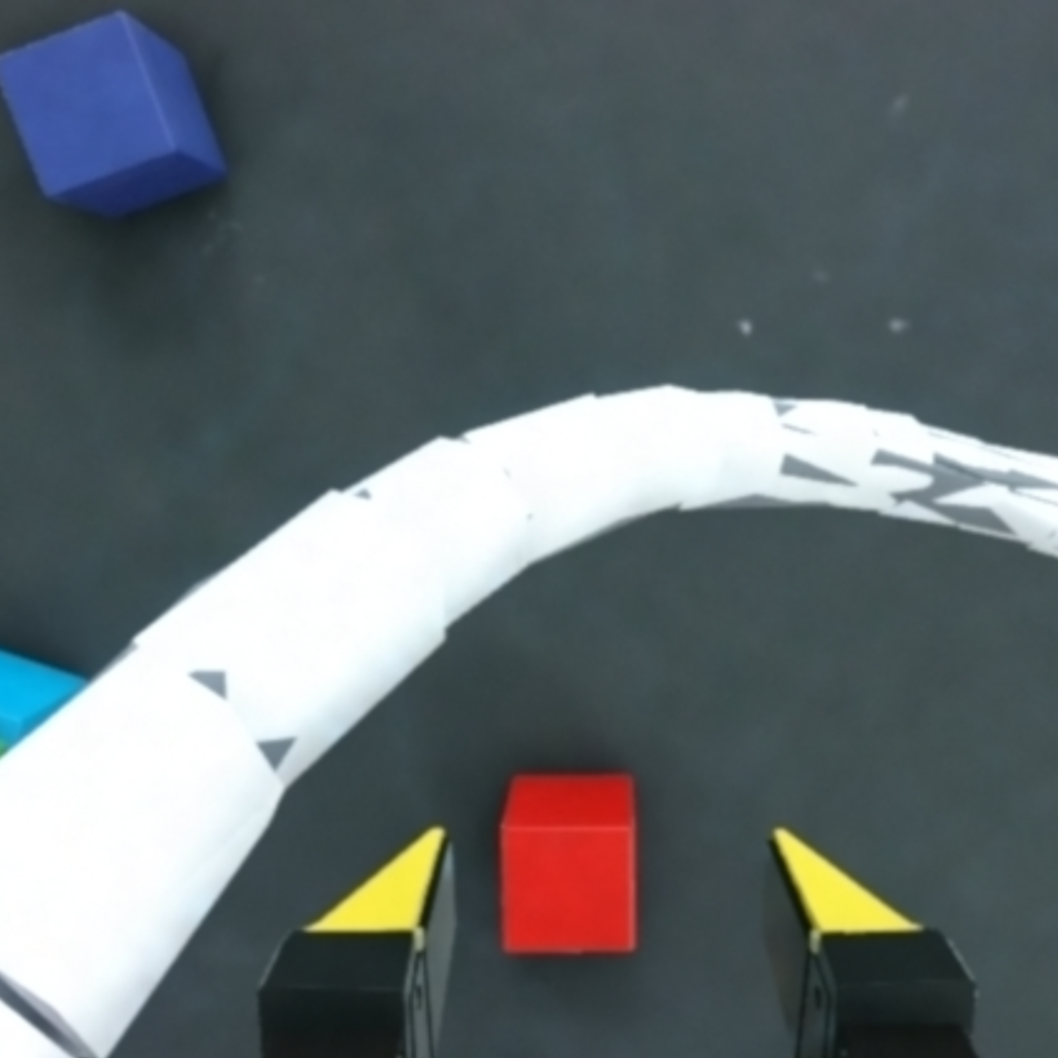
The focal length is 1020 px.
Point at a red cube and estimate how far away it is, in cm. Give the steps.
Position in the image: (552, 856)
Edges: (567, 777), (567, 950)
Size in the image = 950 - 777 = 173 px
Real size ≈ 4.0 cm
Depth = focal length · real size / size in the image = 1020 · 4.0 / 173 = 23.6 cm
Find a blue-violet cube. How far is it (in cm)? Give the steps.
Position in the image: (111, 139)
Edges: (75, 28), (144, 208)
Size in the image = √((144 - 75)² + (208 - 28)²) = 193 px
Real size ≈ 4.0 cm
Depth = focal length · real size / size in the image = 1020 · 4.0 / 193 = 21.1 cm
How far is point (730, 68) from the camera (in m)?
0.239
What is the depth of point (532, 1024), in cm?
26.7
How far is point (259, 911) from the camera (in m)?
0.264
